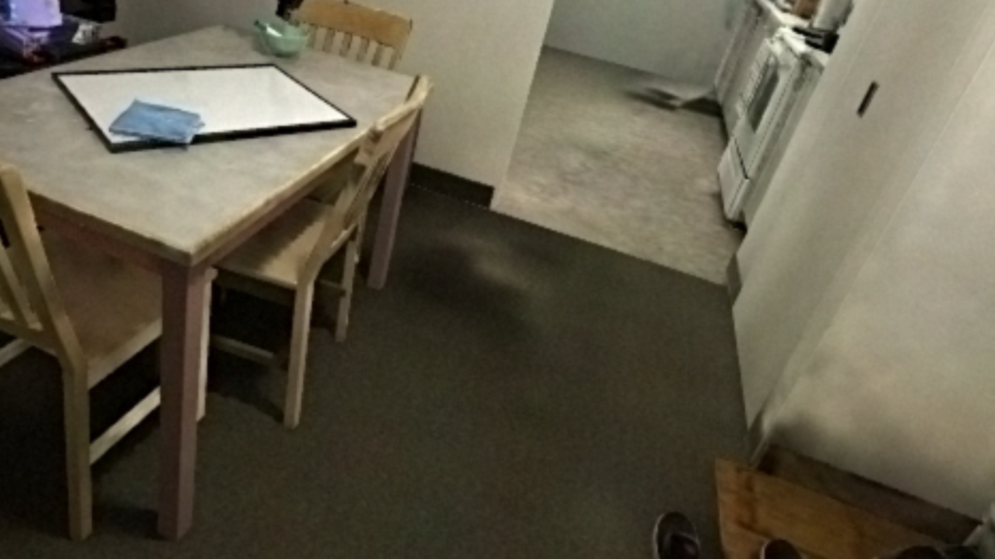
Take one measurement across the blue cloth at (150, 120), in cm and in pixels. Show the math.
Actual size: about 15.8 cm
Opposite edges: (119, 115), (198, 130)
Apparent size = sqrt((198 - 119)^2 + (130 - 115)^2) = 80 px
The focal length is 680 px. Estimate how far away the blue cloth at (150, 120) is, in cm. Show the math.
Depth = focal length * actual size / apparent size = 680 * 15.8 / 80 = 134.3 cm
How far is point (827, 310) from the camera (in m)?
1.76
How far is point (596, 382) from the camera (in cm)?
215.9
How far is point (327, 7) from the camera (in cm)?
228.7
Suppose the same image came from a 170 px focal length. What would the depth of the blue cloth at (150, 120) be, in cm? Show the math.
Depth = focal length * actual size / apparent size = 170 * 15.8 / 80 = 33.6 cm
